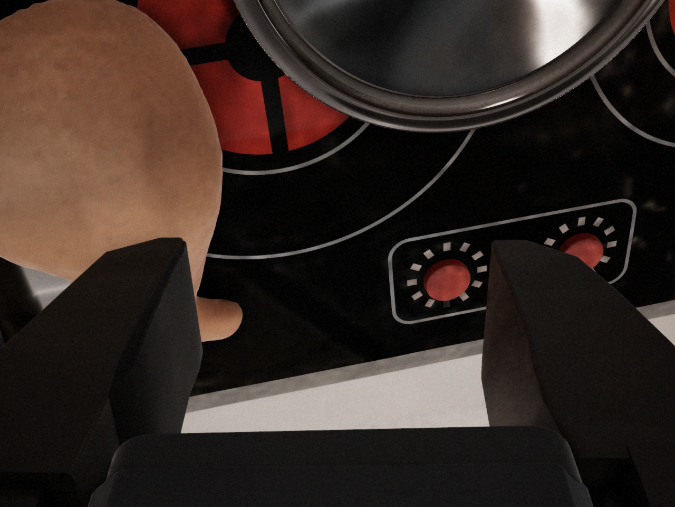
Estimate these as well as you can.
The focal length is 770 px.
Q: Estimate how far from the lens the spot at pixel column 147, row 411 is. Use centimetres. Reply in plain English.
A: The spot at pixel column 147, row 411 appears at a camera distance of 8.8 cm.
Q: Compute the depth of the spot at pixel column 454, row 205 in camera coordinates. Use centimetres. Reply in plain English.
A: The distance from the camera to the spot at pixel column 454, row 205 is 19.1 cm.
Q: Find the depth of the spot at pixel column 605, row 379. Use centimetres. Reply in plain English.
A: In this image, the depth of the spot at pixel column 605, row 379 is roughly 8.1 cm.
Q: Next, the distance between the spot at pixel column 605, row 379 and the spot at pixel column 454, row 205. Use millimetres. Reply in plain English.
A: The segment joining the spot at pixel column 605, row 379 and the spot at pixel column 454, row 205 has a length of 113 mm.
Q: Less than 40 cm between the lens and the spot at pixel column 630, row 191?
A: yes
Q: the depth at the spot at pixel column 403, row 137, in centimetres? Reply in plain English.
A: The distance from the camera to the spot at pixel column 403, row 137 is 17.6 cm.
